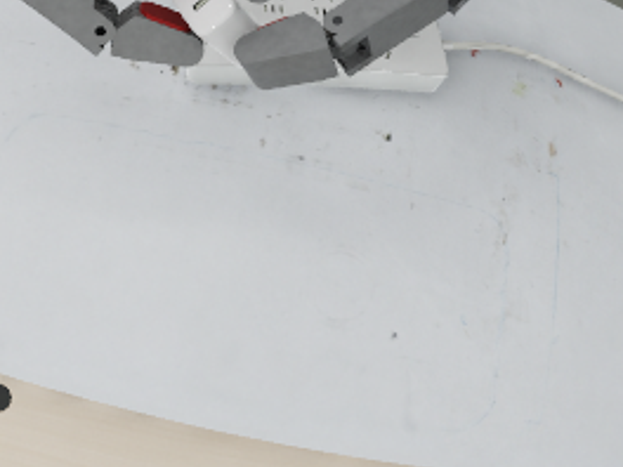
**The spot at <64, 383>: more than 0.15 metres from the lens or not?
(A) Yes (B) No**
(A) Yes

**Report the point-to-point distance between the spot at <574, 463> and the spot at <64, 383>.
(A) 0.734 metres (B) 0.416 metres**
(B) 0.416 metres

**Please compute the straight-line distance between the spot at <333, 154> and the spot at <381, 298>.
(A) 0.245 metres (B) 0.115 metres**
(B) 0.115 metres

**For this image, is the camera closer to the spot at <161, 329> or not, when compared with the spot at <433, 211>?
(A) Yes (B) No**
(A) Yes

